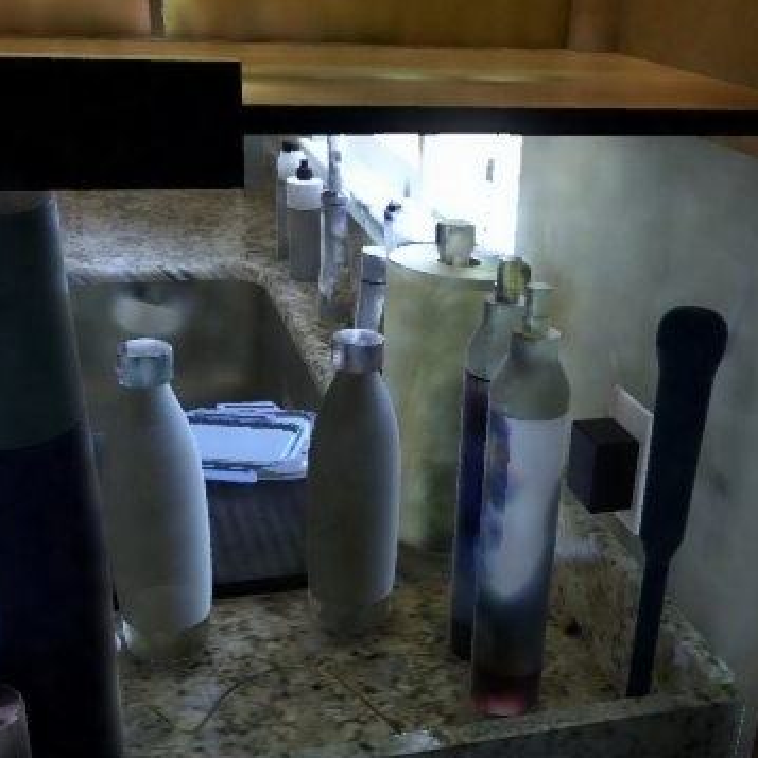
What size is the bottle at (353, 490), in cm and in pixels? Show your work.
Physical size ~ 28.1 cm
Opposite edges: (353, 329), (353, 632)
Size in pixels = 632 - 329 = 303 px
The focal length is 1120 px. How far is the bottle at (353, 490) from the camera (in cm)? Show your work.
Depth = focal length * physical size / size in pixels = 1120 * 28.1 / 303 = 103.9 cm
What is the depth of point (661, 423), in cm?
76.5
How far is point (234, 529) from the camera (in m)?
1.162
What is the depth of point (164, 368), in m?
0.887
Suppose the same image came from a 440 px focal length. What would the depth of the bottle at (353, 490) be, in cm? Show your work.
Depth = focal length * physical size / size in pixels = 440 * 28.1 / 303 = 40.8 cm
